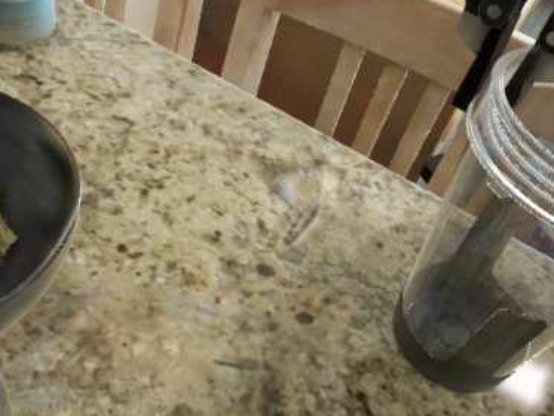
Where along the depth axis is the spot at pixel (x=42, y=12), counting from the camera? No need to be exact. Around 48 centimeters.
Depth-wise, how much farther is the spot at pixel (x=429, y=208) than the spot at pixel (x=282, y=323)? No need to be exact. 9 centimeters, approximately.
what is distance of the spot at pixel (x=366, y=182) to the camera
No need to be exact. Somewhere near 46 centimeters.
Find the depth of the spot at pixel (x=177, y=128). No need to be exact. 46 centimeters or so.
